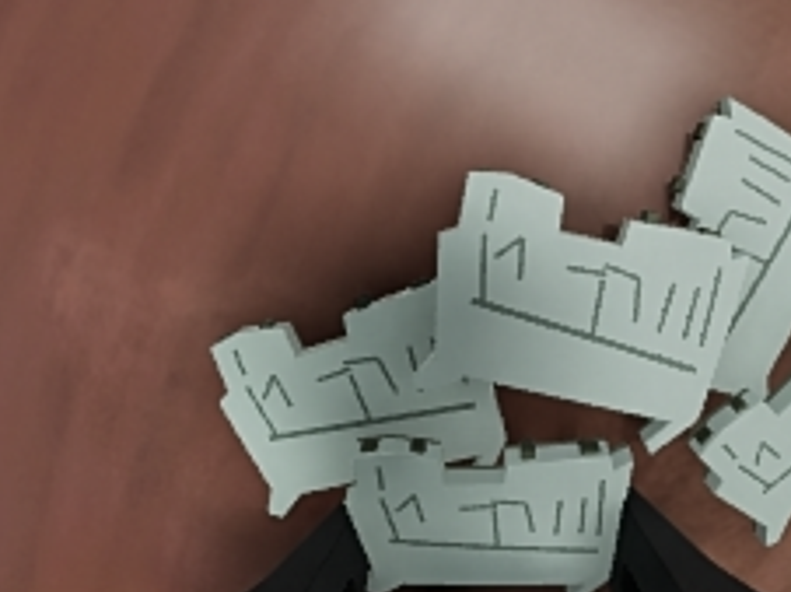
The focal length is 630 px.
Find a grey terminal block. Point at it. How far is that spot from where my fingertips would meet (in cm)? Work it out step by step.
Where the fingertips would meet: at (486, 515), depth ≈ 11.6 cm
Grey terminal block: at (558, 495), depth ≈ 10.2 cm
Forward = object depth − fingertip depth = 10.2 − 11.6 = -1.4 cm
Right of the fingertips ≈ 1.2 cm
Down from the fingertips ≈ -0.6 cm
Distance = √(forward² + right² + down²) = √((-1.4)² + 1.2² + (-0.6)²) = 1.9 cm
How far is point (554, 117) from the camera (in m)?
0.10
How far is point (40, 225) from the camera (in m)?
0.10
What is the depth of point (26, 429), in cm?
11.3
